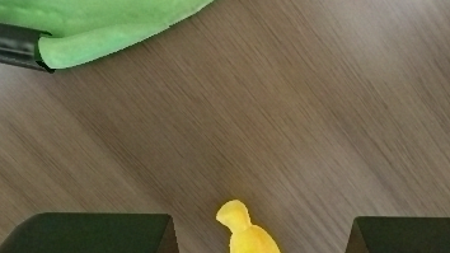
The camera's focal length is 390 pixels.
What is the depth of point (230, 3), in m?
0.135
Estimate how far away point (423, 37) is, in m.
0.138
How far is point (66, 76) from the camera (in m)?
0.143
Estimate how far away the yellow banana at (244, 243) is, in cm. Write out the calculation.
Real size ≈ 1.5 cm
Edge pixels: (230, 247), (270, 236)
Apparent size = √((270 - 230)² + (247 - 236)²) = 41 px
Depth = focal length × real size / apparent size = 390 × 1.5 / 41 = 14.3 cm
